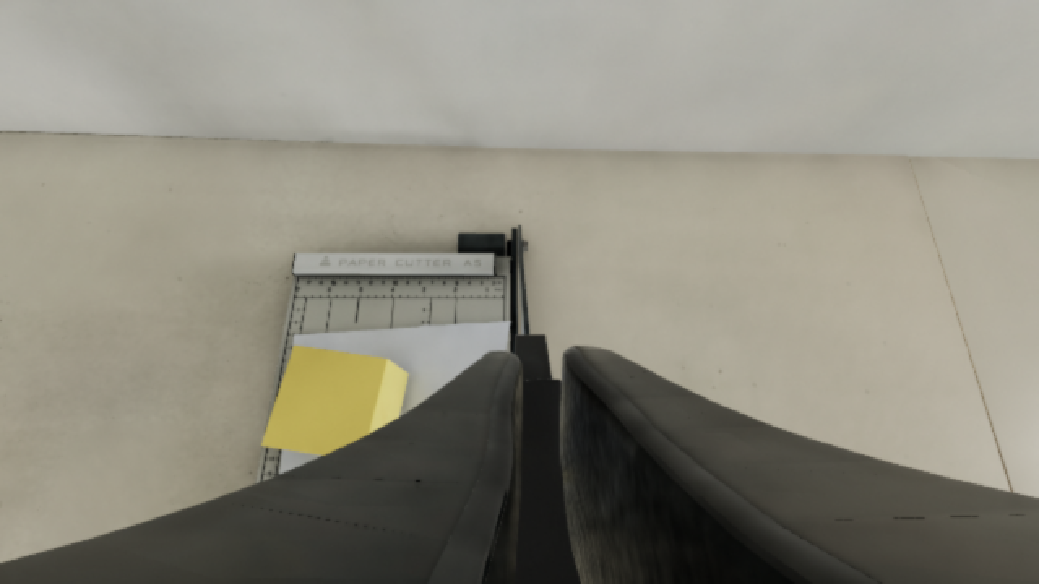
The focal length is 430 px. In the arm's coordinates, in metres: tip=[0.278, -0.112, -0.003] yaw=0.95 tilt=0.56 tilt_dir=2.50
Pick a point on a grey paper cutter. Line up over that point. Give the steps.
Grey paper cutter: pixel (319, 302)
Where the gripper would land: (527, 415)
Offset right in the picture ≈ -0.160 m
Offset up in the picture ≈ 0.095 m
Picture right, in the arm's axes = (cos(yaw), sin(yaw)) = (cos(0.95), sin(0.95)) = (0.582, 0.813)
Picture up, in the arm's axes = (-sin(yaw), cos(yaw)) = (-0.813, 0.582)
Move = offset right × picture right + offset up × picture up = -0.160 × (0.582, 0.813) + 0.095 × (-0.813, 0.582) = (-0.170, -0.075) m
New position = tip + move = (0.278, -0.112) + (-0.170, -0.075) = (0.108, -0.187) m
Length of the move = √((-0.170)² + (-0.075)²) = 0.186 m
Lined up to begin with (within 0.02 m)? 0.186 ≥ 0.02, so no
